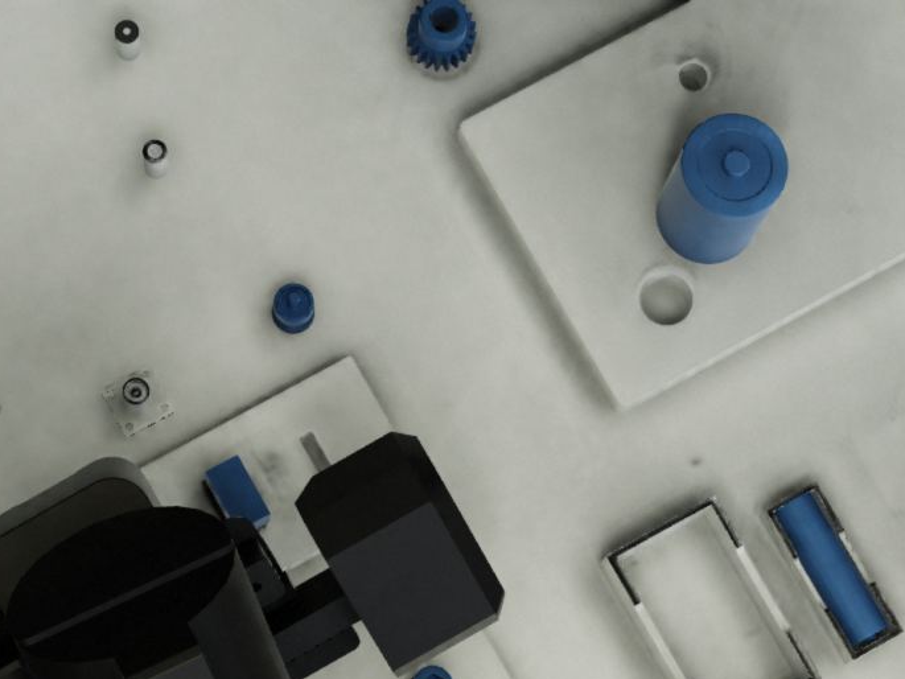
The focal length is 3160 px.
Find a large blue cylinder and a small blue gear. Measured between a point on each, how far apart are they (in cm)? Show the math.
Large blue cylinder: at (710, 176), depth ≈ 94.8 cm
Small blue gear: at (460, 28), depth ≈ 100.3 cm
Gap in the image plane ≈ 9.2 cm
Depth gap = 100.3 - 94.8 = 5.5 cm
Total distance = √(gap in the image plane² + depth gap²) = √(9.2² + 5.5²) = 10.7 cm
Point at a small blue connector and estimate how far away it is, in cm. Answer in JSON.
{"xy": [292, 320], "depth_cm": 98.8}
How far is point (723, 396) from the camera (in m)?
1.01
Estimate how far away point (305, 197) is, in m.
1.01
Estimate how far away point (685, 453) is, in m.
1.01
